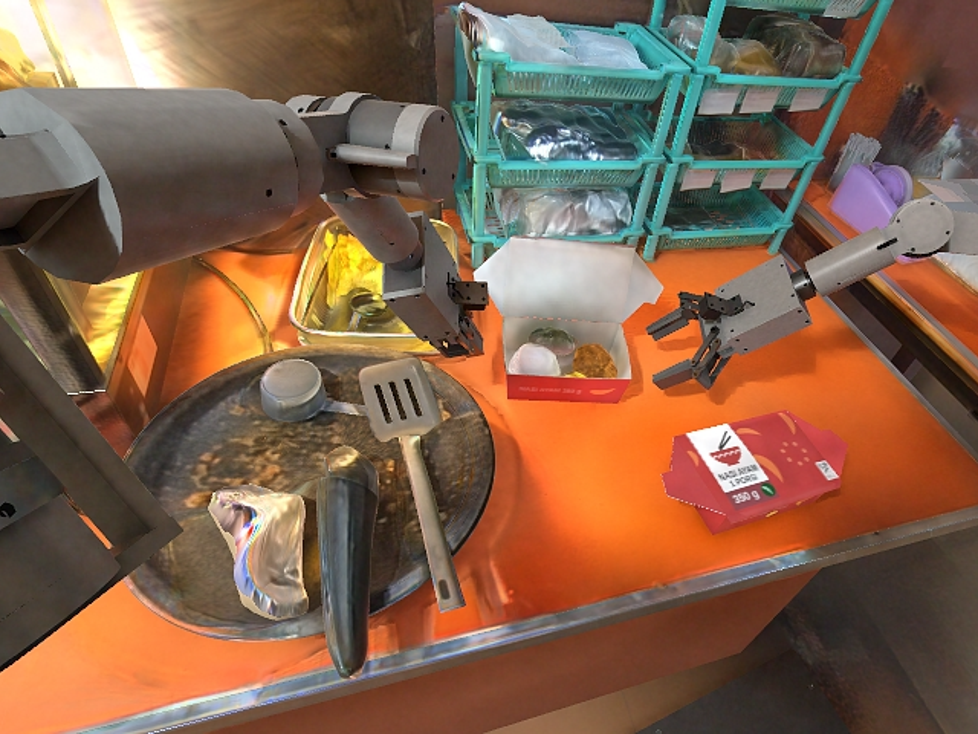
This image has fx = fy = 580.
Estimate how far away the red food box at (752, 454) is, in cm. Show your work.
True size ≈ 12.0 cm
Endpoints: (744, 419), (768, 516)
Size in pixels = √((768 − 744)² + (516 − 419)²) = 100 px
Distance from the camera = focal length × true size ÷ size in pixels = 580 × 12.0 ÷ 100 = 69.6 cm
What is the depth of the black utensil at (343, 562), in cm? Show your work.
True size ≈ 4.1 cm
Endpoints: (319, 562), (371, 562)
Size in pixels = 371 − 319 = 52 px
Distance from the camera = focal length × true size ÷ size in pixels = 580 × 4.1 ÷ 52 = 45.7 cm
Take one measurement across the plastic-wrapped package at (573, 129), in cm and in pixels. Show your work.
True size ≈ 21.6 cm
Endpoints: (492, 129), (623, 129)
Size in pixels = 623 − 492 = 131 px
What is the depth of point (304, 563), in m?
0.532
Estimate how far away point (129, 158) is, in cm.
21.2
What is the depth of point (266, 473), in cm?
59.5
